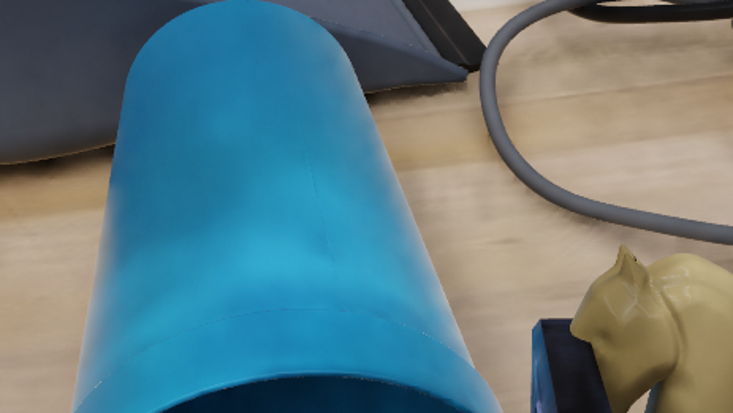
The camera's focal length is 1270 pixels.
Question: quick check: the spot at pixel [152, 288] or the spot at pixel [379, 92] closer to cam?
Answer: the spot at pixel [152, 288]

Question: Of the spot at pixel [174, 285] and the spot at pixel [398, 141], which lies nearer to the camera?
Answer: the spot at pixel [174, 285]

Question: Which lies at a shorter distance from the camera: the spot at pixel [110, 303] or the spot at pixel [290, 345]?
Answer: the spot at pixel [290, 345]

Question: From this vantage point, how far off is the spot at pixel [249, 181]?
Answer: 9.8 inches

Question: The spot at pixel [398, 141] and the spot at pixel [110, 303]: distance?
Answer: 6.0 inches

